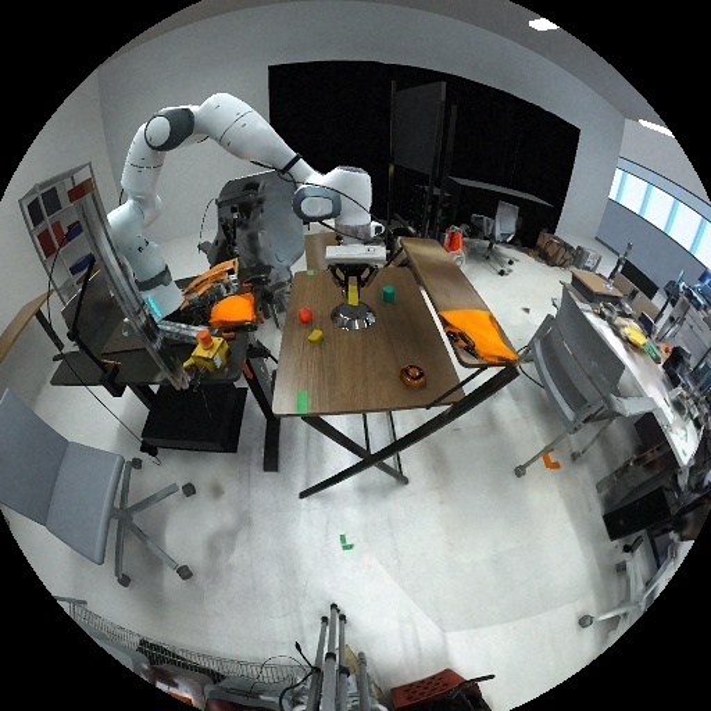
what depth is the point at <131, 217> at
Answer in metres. 0.469
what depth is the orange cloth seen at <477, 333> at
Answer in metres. 0.510
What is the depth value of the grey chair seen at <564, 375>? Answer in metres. 0.847
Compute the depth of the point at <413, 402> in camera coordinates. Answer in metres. 0.584
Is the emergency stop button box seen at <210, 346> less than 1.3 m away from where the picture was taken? yes
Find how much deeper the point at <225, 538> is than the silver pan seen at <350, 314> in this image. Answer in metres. 0.133
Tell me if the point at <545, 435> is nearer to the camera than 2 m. yes
